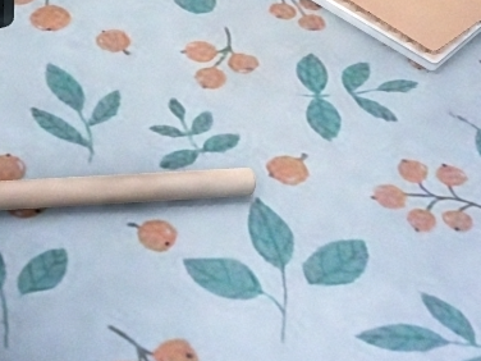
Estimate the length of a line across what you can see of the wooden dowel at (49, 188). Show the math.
True size ≈ 1.7 cm
Opposite edges: (49, 177), (51, 207)
Size in the image = sqrt((51 - 49)^2 + (207 - 177)^2) = 30 px
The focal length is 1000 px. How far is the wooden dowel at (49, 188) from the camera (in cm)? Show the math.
Distance from the camera = focal length * true size / size in the image = 1000 * 1.7 / 30 = 56.7 cm
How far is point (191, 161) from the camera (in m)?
0.618
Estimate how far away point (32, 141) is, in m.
0.617
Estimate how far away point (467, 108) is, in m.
0.681
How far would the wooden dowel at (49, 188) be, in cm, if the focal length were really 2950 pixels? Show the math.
Distance from the camera = focal length * true size / size in the image = 2950 * 1.7 / 30 = 167.2 cm
